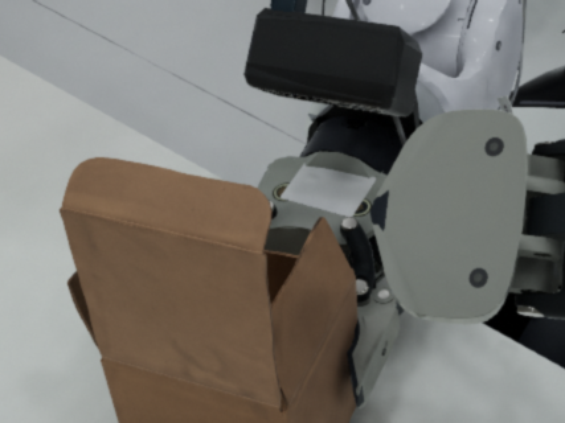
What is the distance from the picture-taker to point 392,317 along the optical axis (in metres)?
0.434

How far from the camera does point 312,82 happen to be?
15.88 inches

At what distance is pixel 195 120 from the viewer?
1.859 m

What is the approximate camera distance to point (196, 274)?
0.333 meters

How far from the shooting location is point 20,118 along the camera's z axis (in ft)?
2.180

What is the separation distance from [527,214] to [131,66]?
1.803 m

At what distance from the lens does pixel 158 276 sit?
342 millimetres

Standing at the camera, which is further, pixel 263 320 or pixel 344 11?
pixel 344 11

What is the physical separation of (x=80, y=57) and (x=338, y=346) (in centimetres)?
174.2

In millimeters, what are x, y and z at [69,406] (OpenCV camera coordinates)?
(-102, 93, 478)

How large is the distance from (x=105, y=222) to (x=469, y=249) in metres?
0.128

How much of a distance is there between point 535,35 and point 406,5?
1.550 metres

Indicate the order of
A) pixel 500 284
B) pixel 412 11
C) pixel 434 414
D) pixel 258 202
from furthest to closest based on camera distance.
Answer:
pixel 412 11
pixel 434 414
pixel 258 202
pixel 500 284

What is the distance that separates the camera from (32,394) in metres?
0.485

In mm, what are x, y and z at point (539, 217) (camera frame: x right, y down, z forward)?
(69, 2, 266)

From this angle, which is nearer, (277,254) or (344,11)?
(277,254)

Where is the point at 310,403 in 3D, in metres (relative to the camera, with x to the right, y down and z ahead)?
(0.011, 0.075, 0.389)

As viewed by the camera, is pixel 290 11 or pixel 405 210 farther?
pixel 290 11

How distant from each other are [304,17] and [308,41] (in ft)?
0.035

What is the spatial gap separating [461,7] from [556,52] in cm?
148.6

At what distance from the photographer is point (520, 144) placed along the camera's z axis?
27.1 centimetres

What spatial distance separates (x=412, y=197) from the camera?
11.32 inches

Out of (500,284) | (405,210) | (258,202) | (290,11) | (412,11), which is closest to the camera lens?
(500,284)
